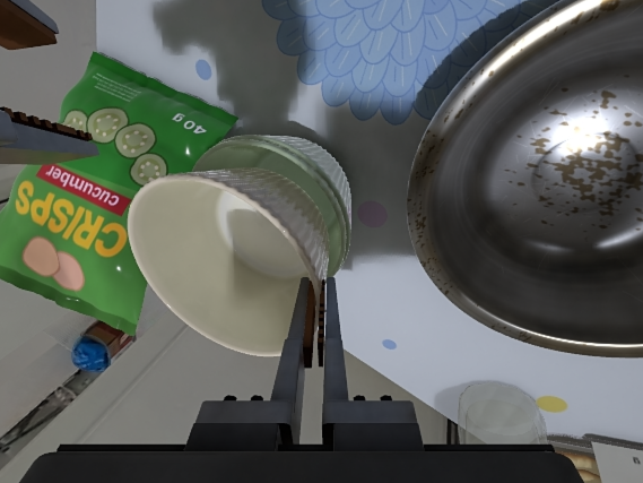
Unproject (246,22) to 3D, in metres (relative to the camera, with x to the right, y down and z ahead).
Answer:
(-0.050, -0.150, 0.201)

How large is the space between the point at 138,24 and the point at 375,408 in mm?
301

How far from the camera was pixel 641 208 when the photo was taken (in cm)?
16.7

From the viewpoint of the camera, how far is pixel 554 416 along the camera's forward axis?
0.30 metres

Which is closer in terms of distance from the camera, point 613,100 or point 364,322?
point 613,100

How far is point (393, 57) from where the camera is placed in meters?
0.18

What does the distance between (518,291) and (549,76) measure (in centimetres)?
12.6

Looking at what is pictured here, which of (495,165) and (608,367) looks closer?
(495,165)

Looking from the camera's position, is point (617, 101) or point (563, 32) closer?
point (563, 32)

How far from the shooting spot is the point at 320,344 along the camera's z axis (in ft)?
0.40

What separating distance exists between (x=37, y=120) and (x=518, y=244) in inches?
9.57

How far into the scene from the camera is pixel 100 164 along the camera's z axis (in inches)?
8.55

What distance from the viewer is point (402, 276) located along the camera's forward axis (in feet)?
0.89

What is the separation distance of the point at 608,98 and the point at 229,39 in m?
0.23

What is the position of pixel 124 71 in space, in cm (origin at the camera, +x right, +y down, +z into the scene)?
(-16.2, -14.1, 25.0)

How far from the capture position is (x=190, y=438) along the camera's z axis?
0.08 m

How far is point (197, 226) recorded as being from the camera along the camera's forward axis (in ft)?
0.66

